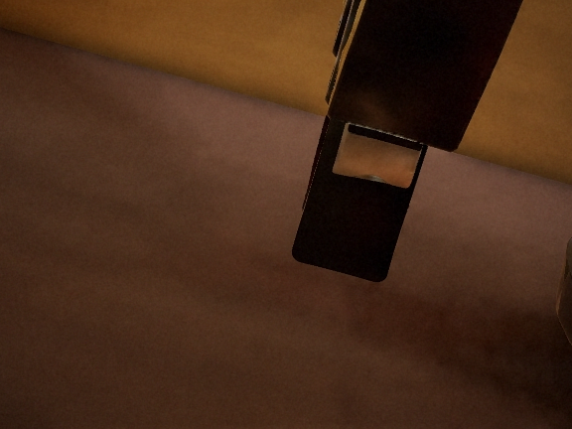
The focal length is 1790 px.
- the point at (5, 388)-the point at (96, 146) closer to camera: point at (5, 388)
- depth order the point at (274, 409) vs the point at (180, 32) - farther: point at (180, 32)
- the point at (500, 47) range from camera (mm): 325
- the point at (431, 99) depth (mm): 341
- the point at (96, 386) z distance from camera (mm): 348
